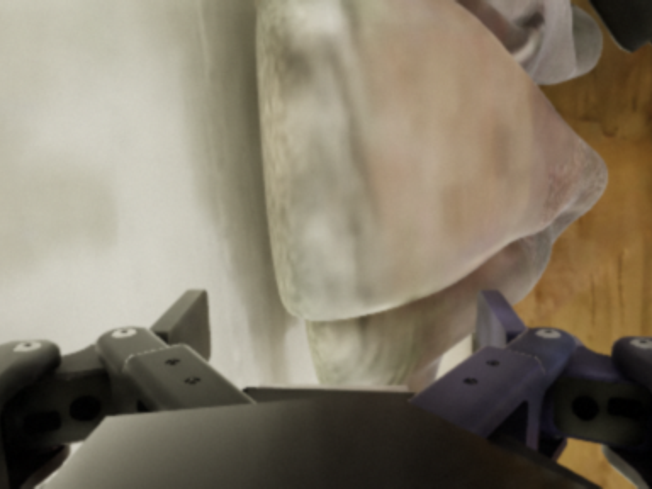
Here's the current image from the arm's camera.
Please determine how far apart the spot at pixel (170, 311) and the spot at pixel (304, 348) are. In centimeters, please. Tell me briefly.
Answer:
~21.9 centimetres
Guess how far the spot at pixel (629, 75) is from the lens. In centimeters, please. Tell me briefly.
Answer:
117.9 centimetres or so.
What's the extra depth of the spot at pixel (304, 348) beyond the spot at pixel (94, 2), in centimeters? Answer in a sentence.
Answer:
The gap is 17.2 centimetres.
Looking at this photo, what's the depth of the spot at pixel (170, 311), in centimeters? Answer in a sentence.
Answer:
I'd estimate 15.5 centimetres.
